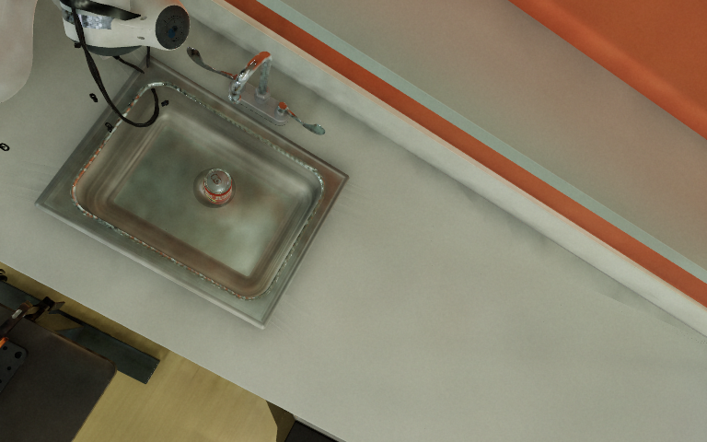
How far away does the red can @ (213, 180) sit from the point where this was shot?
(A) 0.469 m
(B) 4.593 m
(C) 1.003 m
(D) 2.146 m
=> C
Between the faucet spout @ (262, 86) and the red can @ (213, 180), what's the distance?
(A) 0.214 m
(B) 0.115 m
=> A
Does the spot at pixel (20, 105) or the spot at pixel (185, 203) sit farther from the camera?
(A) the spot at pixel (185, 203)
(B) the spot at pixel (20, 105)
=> A
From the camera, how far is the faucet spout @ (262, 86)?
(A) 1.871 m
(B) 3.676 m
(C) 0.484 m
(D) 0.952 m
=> D
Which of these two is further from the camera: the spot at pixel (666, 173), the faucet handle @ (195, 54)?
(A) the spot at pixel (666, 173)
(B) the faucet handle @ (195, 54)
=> B
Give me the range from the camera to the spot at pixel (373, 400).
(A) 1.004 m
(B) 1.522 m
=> A
